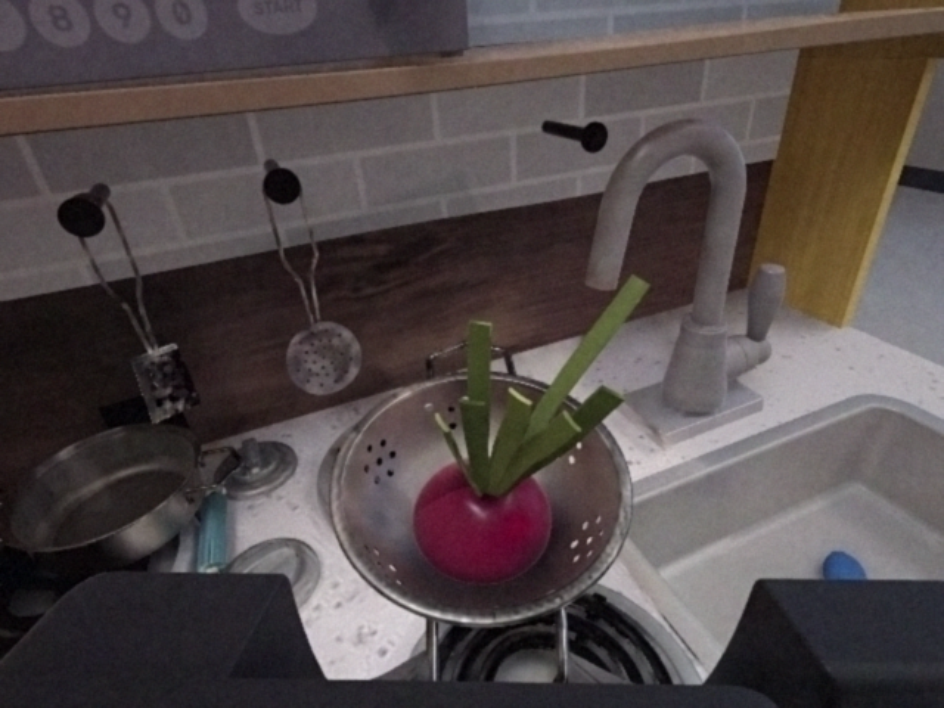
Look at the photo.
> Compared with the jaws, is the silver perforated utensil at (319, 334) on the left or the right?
left
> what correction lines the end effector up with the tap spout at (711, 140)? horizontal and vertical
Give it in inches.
4.6 inches right, 5.4 inches up
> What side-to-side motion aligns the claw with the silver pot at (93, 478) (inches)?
9.7 inches left
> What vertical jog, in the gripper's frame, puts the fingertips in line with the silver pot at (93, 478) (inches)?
2.4 inches down
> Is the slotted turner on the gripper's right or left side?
left
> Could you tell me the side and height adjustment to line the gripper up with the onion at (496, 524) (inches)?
0.1 inches right, 0.7 inches up
